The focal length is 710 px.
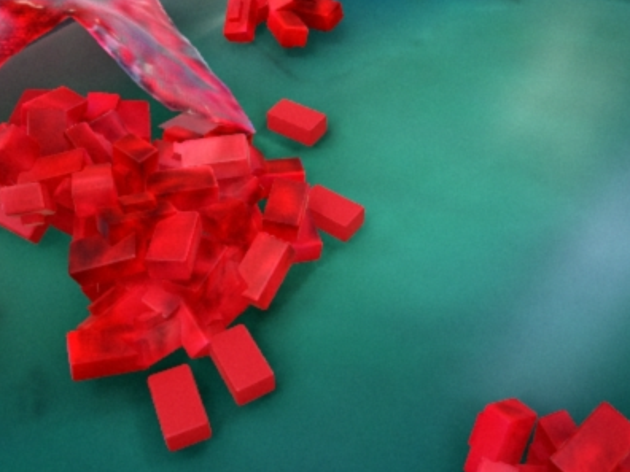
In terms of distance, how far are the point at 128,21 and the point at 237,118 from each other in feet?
0.195

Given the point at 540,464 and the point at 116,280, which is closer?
the point at 540,464

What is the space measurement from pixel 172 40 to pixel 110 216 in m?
0.119

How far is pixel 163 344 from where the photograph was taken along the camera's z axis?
20.2 centimetres

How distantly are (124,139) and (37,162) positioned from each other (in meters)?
0.030

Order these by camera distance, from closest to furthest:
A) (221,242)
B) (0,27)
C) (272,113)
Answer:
(221,242), (0,27), (272,113)

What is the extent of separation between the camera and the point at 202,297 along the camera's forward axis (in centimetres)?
21.0

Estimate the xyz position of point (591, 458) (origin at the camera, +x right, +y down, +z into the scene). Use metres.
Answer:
(0.065, 0.052, 0.164)

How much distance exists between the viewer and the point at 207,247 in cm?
21.8

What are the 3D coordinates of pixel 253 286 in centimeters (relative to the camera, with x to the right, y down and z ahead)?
(-1.8, 1.5, 21.2)

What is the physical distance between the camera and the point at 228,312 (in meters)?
0.215

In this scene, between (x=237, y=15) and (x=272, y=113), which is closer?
(x=272, y=113)

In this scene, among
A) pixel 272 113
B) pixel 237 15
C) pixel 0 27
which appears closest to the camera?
pixel 0 27

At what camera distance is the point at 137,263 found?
0.204 metres

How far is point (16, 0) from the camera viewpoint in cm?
25.7

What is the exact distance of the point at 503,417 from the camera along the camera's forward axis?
0.172 meters

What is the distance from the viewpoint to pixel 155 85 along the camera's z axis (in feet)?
0.845

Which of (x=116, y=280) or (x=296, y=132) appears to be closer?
(x=116, y=280)

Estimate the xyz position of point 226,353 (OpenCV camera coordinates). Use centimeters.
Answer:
(-2.5, 3.3, 20.3)

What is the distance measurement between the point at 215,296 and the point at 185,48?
5.01 inches

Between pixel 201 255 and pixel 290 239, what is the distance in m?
0.028

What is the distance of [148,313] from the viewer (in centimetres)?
20.6

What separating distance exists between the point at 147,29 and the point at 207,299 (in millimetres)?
134
